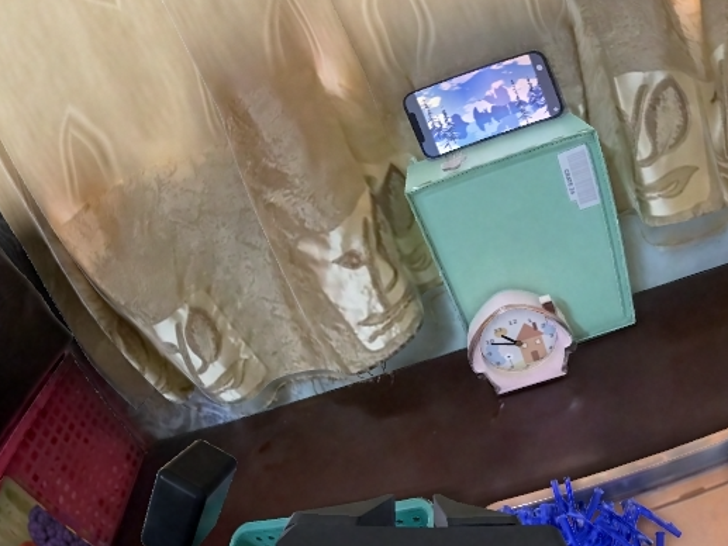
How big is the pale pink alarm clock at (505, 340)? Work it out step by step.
True span ≈ 11.0 cm
Edge pixels: (467, 352), (565, 322)
Apparent span = √((565 − 467)² + (352 − 322)²) = 102 px
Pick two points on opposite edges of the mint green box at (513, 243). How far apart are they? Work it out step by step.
True span ≈ 19.9 cm
Edge pixels: (437, 267), (615, 213)
Apparent span = √((615 − 437)² + (267 − 213)²) = 186 px
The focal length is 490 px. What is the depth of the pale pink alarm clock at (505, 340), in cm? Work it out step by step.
Distance from the camera = focal length × true span ÷ apparent span = 490 × 11.0 ÷ 102 = 52.8 cm
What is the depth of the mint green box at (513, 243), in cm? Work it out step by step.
Distance from the camera = focal length × true span ÷ apparent span = 490 × 19.9 ÷ 186 = 52.4 cm
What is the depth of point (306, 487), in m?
0.559
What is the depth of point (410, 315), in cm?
57.1
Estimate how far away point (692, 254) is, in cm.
62.6
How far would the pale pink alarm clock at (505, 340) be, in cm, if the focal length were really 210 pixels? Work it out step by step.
Distance from the camera = focal length × true span ÷ apparent span = 210 × 11.0 ÷ 102 = 22.6 cm
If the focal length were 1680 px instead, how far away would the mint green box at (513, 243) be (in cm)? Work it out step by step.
Distance from the camera = focal length × true span ÷ apparent span = 1680 × 19.9 ÷ 186 = 179.7 cm
